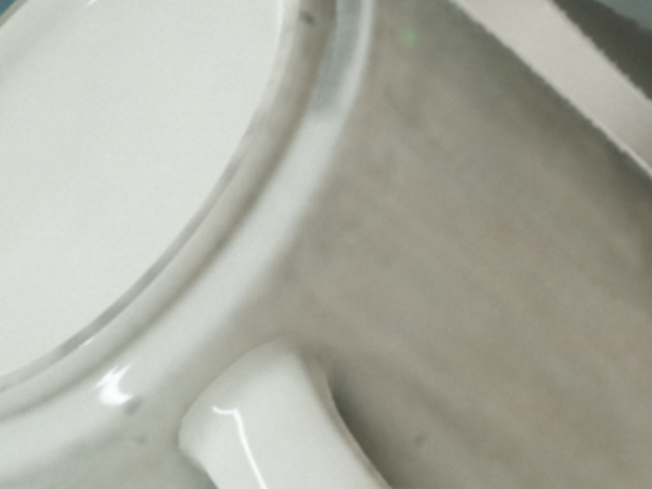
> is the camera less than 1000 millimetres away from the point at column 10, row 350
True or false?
True.
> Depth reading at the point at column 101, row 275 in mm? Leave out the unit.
383
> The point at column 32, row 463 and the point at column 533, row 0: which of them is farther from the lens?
point at column 533, row 0
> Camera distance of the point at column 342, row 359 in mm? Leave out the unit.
370
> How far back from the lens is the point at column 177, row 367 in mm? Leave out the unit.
365
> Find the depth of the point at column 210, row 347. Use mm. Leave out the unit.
364
